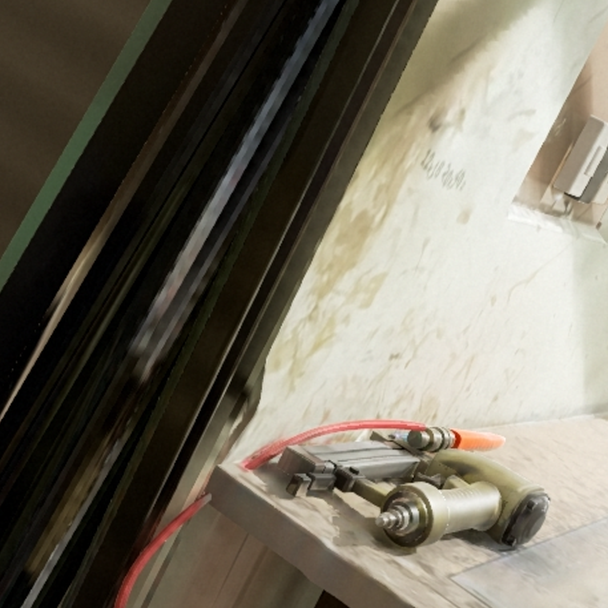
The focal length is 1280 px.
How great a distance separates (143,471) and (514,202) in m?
0.441

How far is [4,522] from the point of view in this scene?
0.907 metres

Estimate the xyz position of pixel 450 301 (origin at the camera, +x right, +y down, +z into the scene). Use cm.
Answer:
(12.6, -0.2, 109.9)

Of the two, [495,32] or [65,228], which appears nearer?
[65,228]

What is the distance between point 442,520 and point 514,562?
12.0 centimetres

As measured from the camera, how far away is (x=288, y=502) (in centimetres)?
90.7

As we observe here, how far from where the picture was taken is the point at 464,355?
1.194 m

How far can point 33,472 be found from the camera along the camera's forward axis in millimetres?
902

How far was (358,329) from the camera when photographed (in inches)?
38.68

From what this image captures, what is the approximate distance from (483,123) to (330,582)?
363 mm

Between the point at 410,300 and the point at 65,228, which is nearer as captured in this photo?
the point at 65,228

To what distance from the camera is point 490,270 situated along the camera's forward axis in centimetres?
113.5

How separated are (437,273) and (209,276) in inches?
8.18

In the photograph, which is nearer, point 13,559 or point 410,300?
point 13,559

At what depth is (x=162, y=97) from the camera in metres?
0.823

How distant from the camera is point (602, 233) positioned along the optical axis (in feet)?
4.444

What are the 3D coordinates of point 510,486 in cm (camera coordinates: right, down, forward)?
(16.4, 14.5, 101.0)

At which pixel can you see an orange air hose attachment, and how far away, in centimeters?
[435,437], 106.8 centimeters
